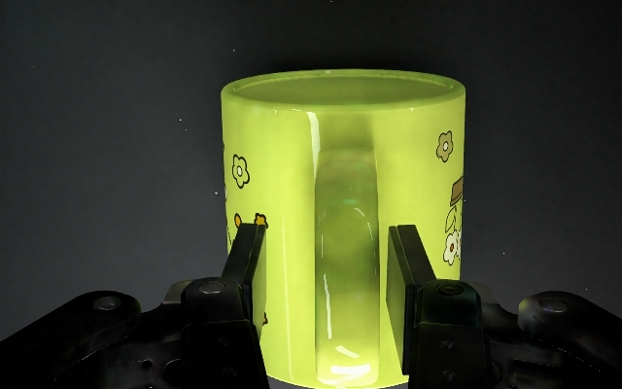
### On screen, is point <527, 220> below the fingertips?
No

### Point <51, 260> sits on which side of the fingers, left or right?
Left

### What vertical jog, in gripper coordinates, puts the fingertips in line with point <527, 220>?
Down 3.0 cm

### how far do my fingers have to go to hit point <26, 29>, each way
Left 11.6 cm / up 5.0 cm / forward 11.6 cm

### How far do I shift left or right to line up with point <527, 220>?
Right 9.0 cm

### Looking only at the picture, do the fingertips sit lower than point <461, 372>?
No

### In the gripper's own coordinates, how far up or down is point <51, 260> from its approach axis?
Down 4.8 cm

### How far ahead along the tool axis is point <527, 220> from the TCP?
12.0 cm

